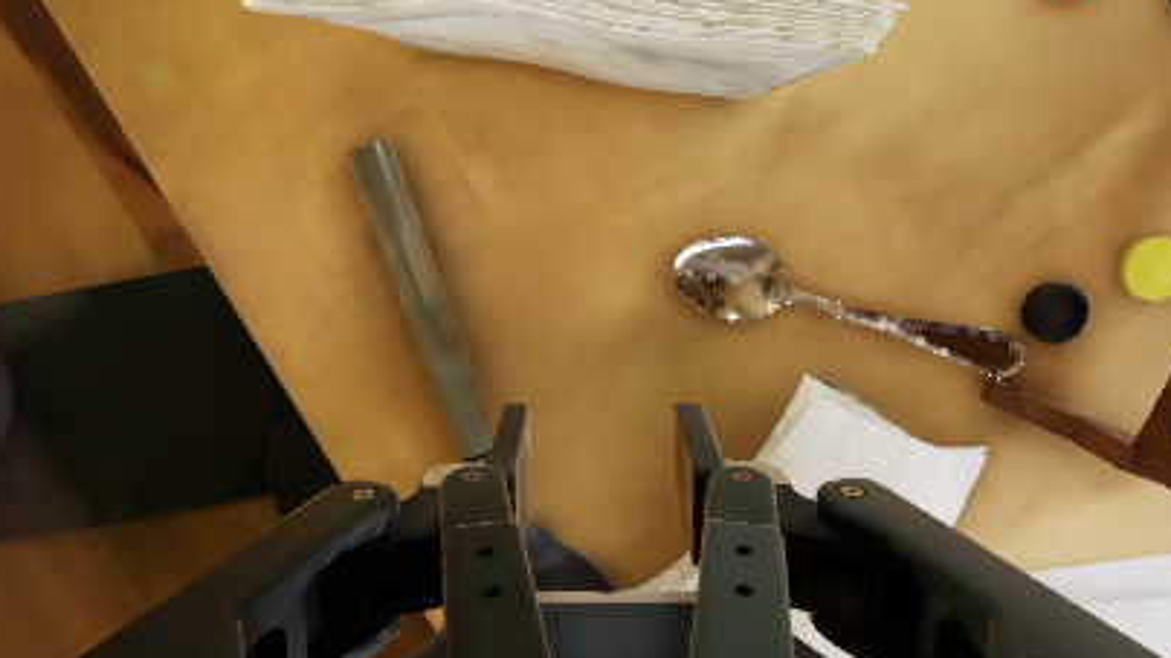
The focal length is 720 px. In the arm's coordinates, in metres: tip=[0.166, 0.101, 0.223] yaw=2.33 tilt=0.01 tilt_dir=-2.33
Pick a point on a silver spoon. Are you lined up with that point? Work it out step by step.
Silver spoon: at (763, 282)
Going straight down, the gripper lands at: (593, 285)
Offset right in the picture ~ 0.086 m
Offset up in the picture ~ 0.002 m
Picture right, in the arm's axes = (cos(yaw), sin(yaw)) = (cos(2.33), sin(2.33)) = (-0.688, 0.725)
Picture up, in the arm's axes = (-sin(yaw), cos(yaw)) = (-0.725, -0.688)
Move = offset right * picture right + offset up * picture up = 0.086 * (-0.688, 0.725) + 0.002 * (-0.725, -0.688) = (-0.061, 0.061) m
Goal = tip + move = (0.166, 0.101) + (-0.061, 0.061) = (0.105, 0.162) m
Length of the move = sqrt((-0.061)**2 + 0.061**2) = 0.086 m
Lined up (within 0.02 m)? 0.086 >= 0.02, so no
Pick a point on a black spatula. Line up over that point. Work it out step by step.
Black spatula: at (430, 297)
Going straight down, the gripper lands at: (593, 285)
Offset right in the picture ~ -0.077 m
Offset up in the picture ~ 0.000 m
Picture right, in the arm's axes = (cos(yaw), sin(yaw)) = (cos(2.33), sin(2.33)) = (-0.688, 0.725)
Picture up, in the arm's axes = (-sin(yaw), cos(yaw)) = (-0.725, -0.688)
Move = offset right * picture right + offset up * picture up = -0.077 * (-0.688, 0.725) + 0.000 * (-0.725, -0.688) = (0.053, -0.056) m
Goal = tip + move = (0.166, 0.101) + (0.053, -0.056) = (0.219, 0.045) m
Length of the move = sqrt(0.053**2 + (-0.056)**2) = 0.077 m
Lined up before moving (within 0.02 m)? 0.077 >= 0.02, so no
